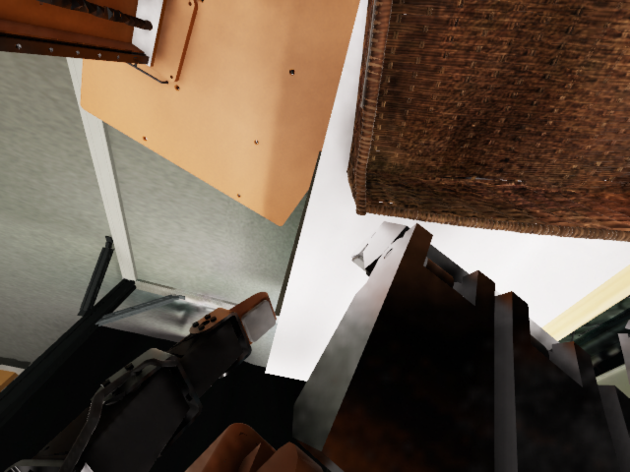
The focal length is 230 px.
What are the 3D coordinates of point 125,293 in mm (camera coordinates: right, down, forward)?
(-1124, 342, 1364)

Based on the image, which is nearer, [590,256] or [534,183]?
[534,183]

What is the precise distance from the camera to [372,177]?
0.916ft

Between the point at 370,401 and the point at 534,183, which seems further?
the point at 534,183

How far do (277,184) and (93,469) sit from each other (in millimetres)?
644

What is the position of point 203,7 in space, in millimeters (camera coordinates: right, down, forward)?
(-233, -476, 479)

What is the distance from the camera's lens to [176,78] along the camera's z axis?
1.784 feet

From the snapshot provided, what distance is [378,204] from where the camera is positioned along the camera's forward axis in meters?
0.212

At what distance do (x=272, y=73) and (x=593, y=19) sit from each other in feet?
1.678

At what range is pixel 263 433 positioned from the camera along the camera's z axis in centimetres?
154.0

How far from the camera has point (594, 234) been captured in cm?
19.6

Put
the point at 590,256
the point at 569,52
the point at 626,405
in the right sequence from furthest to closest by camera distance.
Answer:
the point at 590,256 > the point at 569,52 > the point at 626,405

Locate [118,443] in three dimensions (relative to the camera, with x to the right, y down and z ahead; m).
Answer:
(-0.083, 0.088, 0.097)

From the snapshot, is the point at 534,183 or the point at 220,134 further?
the point at 220,134

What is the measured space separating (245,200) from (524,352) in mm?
728

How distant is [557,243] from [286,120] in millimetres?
583

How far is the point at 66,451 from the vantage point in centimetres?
8.8

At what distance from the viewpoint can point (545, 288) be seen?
0.394 metres

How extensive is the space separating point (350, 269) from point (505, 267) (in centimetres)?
25.0

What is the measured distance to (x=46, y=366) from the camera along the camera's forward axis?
39.06 inches

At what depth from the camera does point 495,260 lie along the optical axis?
14.54 inches

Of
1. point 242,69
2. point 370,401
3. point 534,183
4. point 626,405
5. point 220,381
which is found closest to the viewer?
point 370,401

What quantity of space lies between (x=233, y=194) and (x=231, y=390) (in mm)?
1638
